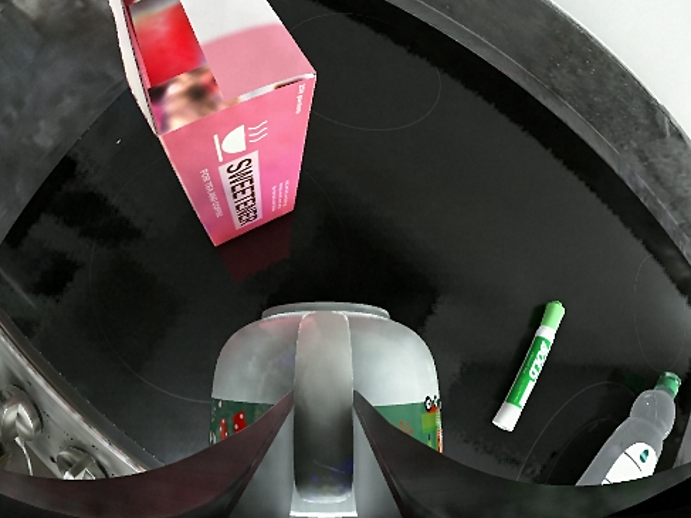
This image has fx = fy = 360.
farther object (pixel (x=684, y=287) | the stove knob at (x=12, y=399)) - Pixel (x=684, y=287)
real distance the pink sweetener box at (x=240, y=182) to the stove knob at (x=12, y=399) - 25.4 cm
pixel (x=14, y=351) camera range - 19.8 cm
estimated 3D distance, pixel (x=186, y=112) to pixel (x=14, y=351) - 25.7 cm
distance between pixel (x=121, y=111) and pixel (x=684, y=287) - 72.3 cm
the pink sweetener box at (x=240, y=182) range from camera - 18.6 cm
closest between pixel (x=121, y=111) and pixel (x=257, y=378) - Pixel (x=257, y=378)
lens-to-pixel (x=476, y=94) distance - 34.5 cm
